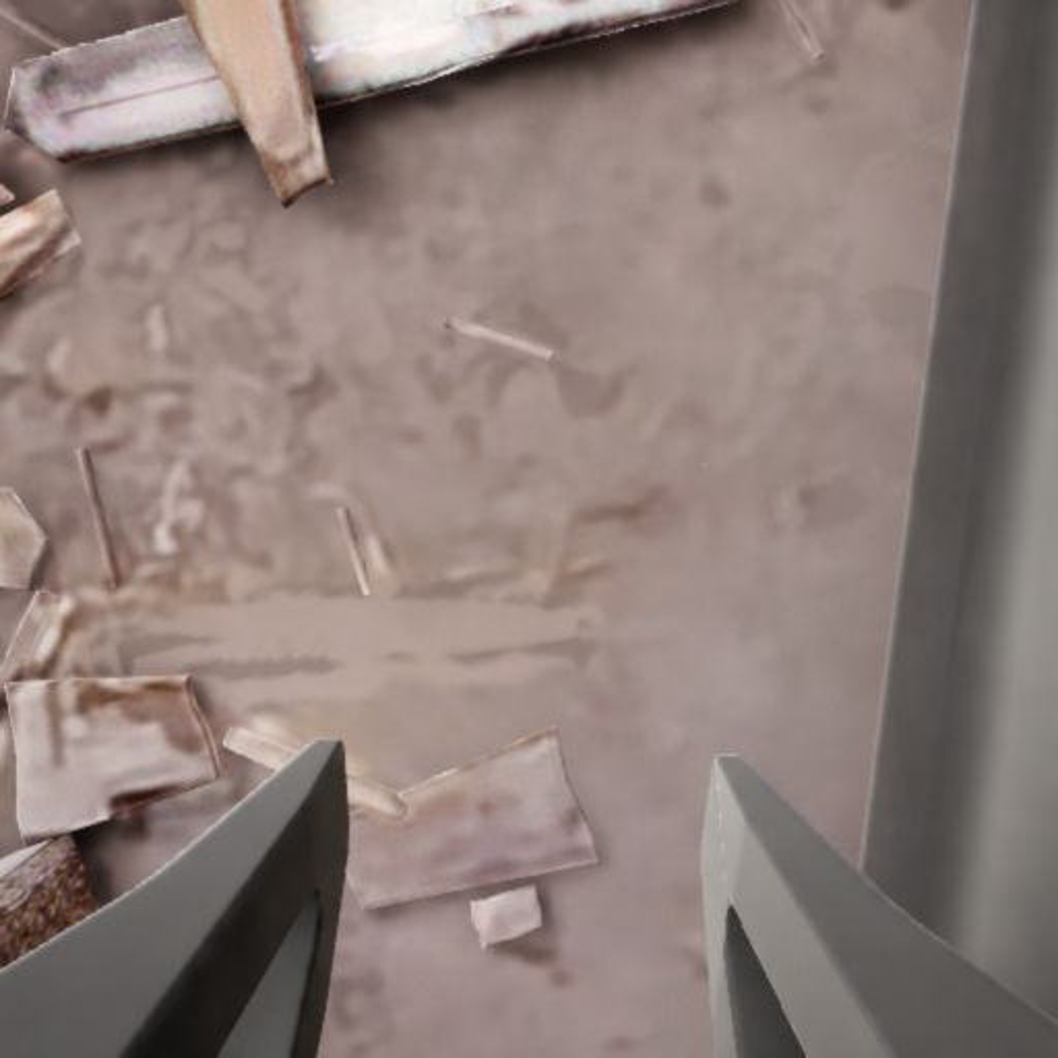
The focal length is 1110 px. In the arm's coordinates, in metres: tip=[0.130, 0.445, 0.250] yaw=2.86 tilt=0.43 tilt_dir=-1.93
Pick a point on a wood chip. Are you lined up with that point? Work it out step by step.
Wood chip: at (532, 835)
Where the gripper would land: (508, 598)
Offset right in the image ≈ 0.008 m
Offset up in the image ≈ -0.057 m
Image right, in the arm's axes = (cos(yaw), sin(yaw)) = (cos(2.86), sin(2.86)) = (-0.961, 0.278)
Image up, in the arm's axes = (-sin(yaw), cos(yaw)) = (-0.278, -0.961)
Move = offset right × image right + offset up × image up = 0.008 × (-0.961, 0.278) + (-0.057) × (-0.278, -0.961) = (0.008, 0.057) m
Target = tip + move = (0.130, 0.445) + (0.008, 0.057) = (0.138, 0.502) m
Length of the move = √(0.008² + 0.057²) = 0.058 m
Lined up (within 0.02 m)? 0.058 ≥ 0.02, so no
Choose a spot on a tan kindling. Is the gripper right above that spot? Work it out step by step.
Tan kindling: at (257, 52)
Where the gripper would land: (508, 598)
Offset right in the image ≈ -0.060 m
Offset up in the image ≈ 0.120 m
Image right, in the arm's axes = (cos(yaw), sin(yaw)) = (cos(2.86), sin(2.86)) = (-0.961, 0.278)
Image up, in the arm's axes = (-sin(yaw), cos(yaw)) = (-0.278, -0.961)
Move = offset right × image right + offset up × image up = -0.060 × (-0.961, 0.278) + 0.120 × (-0.278, -0.961) = (0.024, -0.132) m
Target = tip + move = (0.130, 0.445) + (0.024, -0.132) = (0.154, 0.313) m
Length of the move = √(0.024² + (-0.132)²) = 0.134 m
Lined up (within 0.02 m)? 0.134 ≥ 0.02, so no
